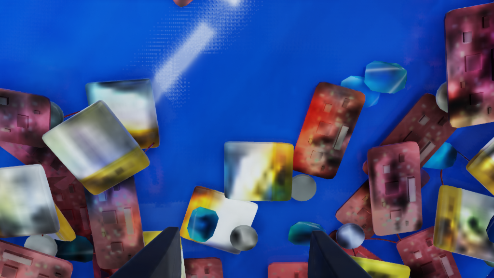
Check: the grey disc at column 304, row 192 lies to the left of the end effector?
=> no
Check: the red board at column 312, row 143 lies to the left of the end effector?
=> no
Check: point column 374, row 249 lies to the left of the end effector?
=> no
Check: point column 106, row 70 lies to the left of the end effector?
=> yes
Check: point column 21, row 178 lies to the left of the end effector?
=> yes
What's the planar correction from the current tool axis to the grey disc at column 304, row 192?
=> right by 20 mm / down by 13 mm
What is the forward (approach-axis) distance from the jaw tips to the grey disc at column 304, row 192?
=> 45 mm
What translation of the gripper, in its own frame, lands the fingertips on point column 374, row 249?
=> right by 48 mm / down by 37 mm / forward by 43 mm
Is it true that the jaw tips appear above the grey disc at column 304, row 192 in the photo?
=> no
